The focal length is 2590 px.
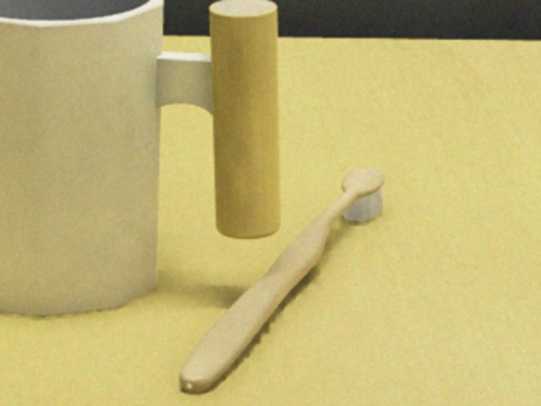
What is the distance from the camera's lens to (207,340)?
33.88 inches

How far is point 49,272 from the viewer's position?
2.920ft

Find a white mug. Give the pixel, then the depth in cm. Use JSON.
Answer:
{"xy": [19, 124], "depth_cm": 87.2}

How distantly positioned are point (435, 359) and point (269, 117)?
0.10 m

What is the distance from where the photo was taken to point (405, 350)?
34.67 inches

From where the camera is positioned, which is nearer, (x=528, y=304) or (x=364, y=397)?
(x=364, y=397)

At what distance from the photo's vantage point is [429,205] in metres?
1.01

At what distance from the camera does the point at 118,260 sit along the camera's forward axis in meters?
0.90

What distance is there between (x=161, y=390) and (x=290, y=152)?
9.46 inches

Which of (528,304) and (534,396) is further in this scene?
(528,304)

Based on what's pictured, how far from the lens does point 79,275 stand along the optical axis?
894 mm

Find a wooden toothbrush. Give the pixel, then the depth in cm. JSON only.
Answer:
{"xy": [364, 203], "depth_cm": 99.0}

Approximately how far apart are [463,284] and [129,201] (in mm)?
129

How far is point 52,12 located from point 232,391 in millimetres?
174

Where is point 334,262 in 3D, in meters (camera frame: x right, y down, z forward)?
(0.024, 0.022, 0.954)

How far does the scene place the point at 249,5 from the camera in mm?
881

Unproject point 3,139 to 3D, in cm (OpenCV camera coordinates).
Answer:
(-9.0, -2.1, 87.5)

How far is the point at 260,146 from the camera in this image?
885mm
